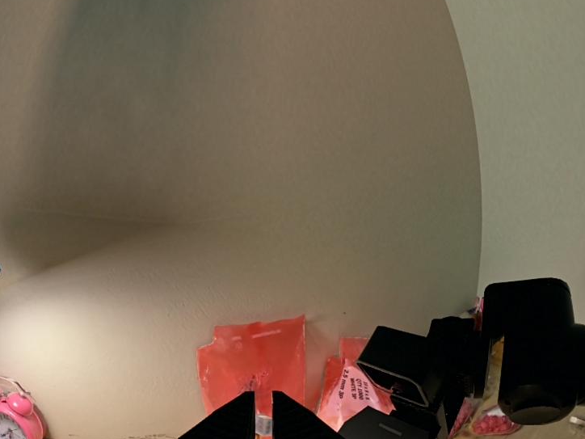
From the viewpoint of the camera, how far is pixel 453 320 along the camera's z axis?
22.2 centimetres

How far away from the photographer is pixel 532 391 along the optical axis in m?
0.143

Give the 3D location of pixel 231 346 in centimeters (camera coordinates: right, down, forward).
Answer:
(-7.5, 16.2, 34.5)

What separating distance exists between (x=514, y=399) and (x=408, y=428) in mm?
90

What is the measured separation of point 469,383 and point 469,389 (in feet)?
0.042

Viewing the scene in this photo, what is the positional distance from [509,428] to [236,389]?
16.37 inches

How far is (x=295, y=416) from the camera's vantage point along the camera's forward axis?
99mm

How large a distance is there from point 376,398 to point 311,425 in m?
0.338

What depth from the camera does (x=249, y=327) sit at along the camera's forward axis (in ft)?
1.221

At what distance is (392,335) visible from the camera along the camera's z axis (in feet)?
0.533

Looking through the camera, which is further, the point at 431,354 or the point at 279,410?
the point at 431,354

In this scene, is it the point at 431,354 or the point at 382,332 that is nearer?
the point at 431,354

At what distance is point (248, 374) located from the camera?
346 mm

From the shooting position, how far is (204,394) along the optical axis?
339 mm

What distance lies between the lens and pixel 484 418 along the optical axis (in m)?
0.308

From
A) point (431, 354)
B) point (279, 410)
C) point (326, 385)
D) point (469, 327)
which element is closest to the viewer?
point (279, 410)

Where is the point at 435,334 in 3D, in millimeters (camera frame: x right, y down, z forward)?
(124, 99, 222)

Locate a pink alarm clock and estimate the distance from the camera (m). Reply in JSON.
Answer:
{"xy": [13, 408], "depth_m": 0.189}
